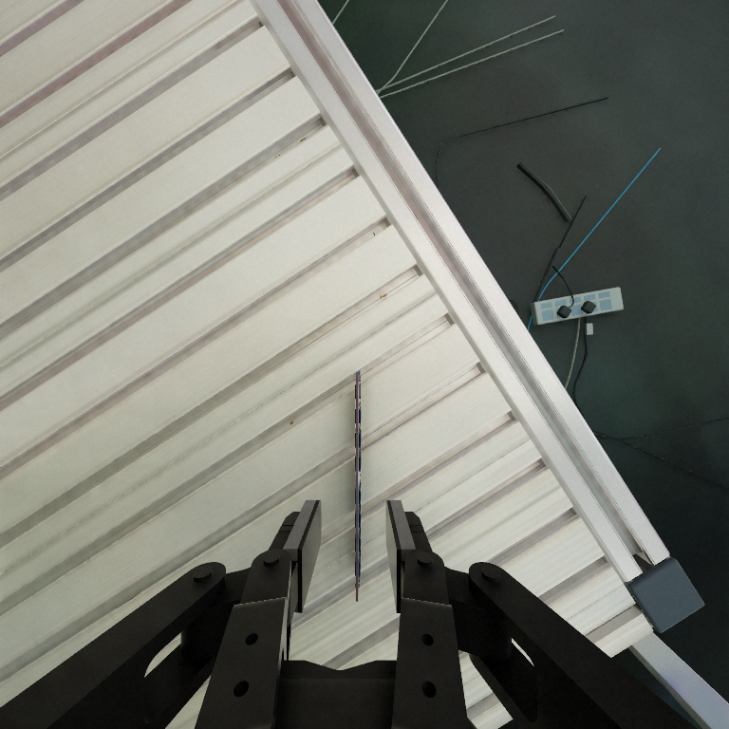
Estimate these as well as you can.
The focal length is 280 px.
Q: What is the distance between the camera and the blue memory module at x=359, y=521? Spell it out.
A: one hundred seventy-one millimetres
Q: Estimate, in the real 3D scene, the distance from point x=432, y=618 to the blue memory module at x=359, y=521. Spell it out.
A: one hundred sixteen millimetres
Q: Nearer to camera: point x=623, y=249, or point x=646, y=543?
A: point x=646, y=543
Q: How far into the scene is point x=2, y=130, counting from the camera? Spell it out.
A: one hundred ninety millimetres
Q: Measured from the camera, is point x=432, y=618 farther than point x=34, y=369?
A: no
